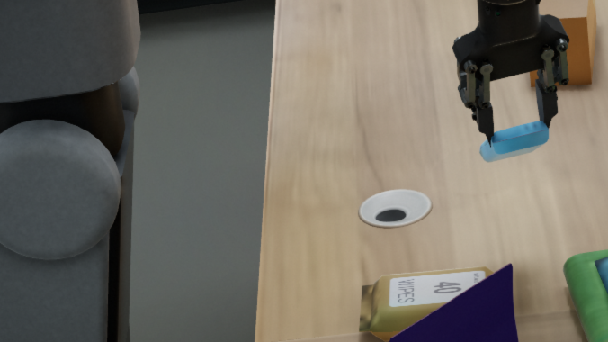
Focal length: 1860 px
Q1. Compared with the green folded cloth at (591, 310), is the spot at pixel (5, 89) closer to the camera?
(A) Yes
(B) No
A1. B

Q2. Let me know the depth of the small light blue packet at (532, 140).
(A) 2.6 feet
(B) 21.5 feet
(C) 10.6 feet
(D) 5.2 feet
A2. D

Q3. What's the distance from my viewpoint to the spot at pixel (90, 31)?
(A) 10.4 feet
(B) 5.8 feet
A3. B

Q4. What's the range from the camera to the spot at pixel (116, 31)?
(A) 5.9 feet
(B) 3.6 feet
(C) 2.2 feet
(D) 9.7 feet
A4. A

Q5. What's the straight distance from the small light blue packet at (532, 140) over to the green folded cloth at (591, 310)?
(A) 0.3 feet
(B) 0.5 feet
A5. B

